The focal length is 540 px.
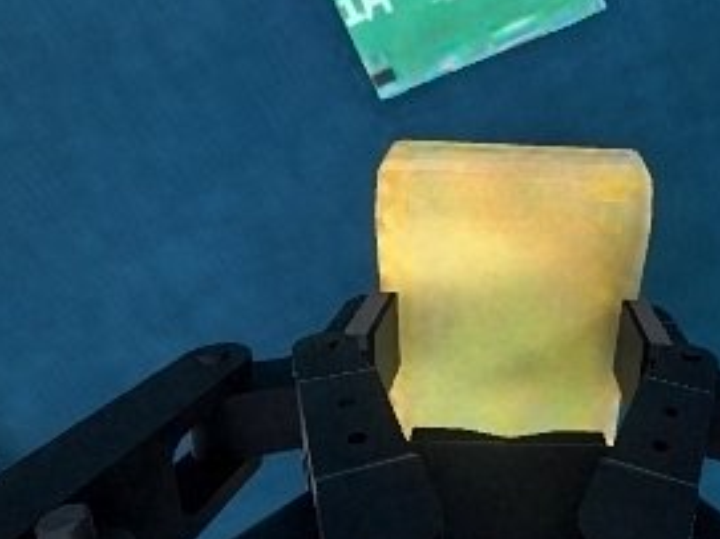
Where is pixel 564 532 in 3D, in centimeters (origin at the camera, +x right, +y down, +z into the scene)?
(2.6, 3.3, 6.3)

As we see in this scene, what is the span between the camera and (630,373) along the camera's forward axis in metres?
0.11

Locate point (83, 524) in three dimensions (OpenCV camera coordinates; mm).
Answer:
(-29, 30, 79)

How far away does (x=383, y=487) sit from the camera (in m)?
0.06

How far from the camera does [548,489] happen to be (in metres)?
0.07

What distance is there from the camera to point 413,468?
0.07 meters

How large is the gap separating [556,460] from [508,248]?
2.56 inches

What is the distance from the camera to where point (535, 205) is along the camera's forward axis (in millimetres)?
126

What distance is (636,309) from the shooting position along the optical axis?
120 mm

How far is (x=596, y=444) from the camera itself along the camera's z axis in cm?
7.7

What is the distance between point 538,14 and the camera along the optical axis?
0.594 ft

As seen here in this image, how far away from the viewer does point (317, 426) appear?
0.08 metres

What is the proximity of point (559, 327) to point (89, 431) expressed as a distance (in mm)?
97

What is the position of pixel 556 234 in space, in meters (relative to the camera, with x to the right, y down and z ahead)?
(0.050, -0.009, 0.125)

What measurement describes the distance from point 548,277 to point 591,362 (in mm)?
29
